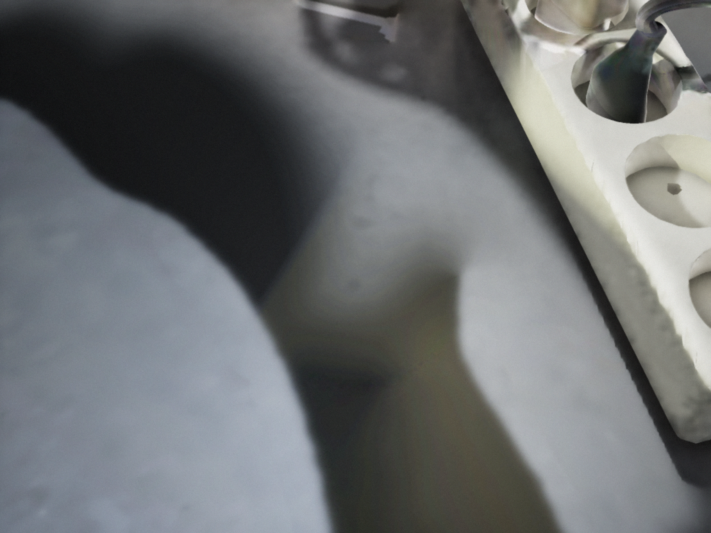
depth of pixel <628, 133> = 0.291 meters
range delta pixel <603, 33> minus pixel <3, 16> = -0.064 meters
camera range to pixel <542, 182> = 0.328 meters
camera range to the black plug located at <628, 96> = 0.292 meters
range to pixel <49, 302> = 0.301 meters
